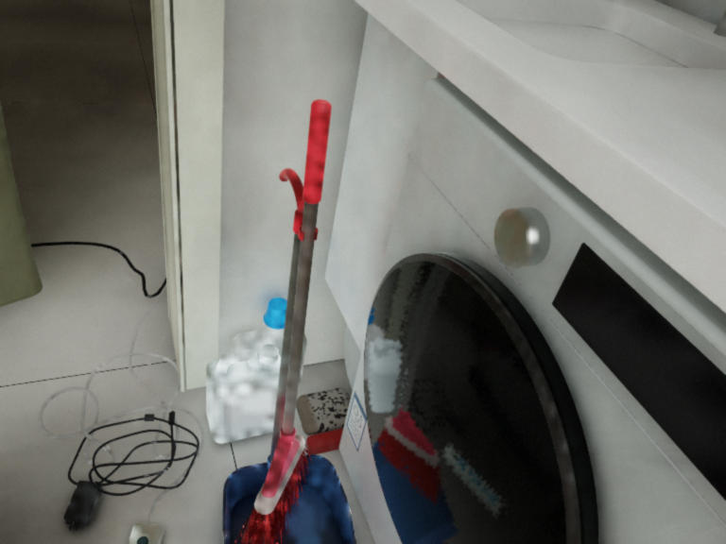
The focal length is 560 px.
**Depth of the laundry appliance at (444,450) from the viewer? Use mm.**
681

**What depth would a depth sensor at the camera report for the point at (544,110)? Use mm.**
519

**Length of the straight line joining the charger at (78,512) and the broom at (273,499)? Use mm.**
395

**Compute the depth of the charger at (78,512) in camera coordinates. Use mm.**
1029

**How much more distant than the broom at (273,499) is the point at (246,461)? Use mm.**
281

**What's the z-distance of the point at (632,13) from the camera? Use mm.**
989

